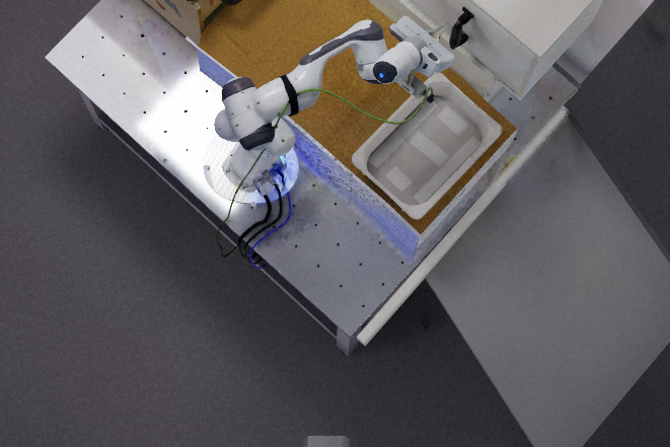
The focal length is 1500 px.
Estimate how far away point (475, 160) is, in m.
4.688
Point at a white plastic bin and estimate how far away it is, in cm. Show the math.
Position in the image: (454, 136)
Edge pixels: (383, 190), (470, 99)
Size in the image = sqrt((470 - 383)^2 + (190 - 99)^2) = 126 px
Real size ≈ 41.2 cm
Depth = focal length * real size / size in the image = 1500 * 41.2 / 126 = 490.5 cm
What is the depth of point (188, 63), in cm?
507.3
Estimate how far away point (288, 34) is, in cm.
490.6
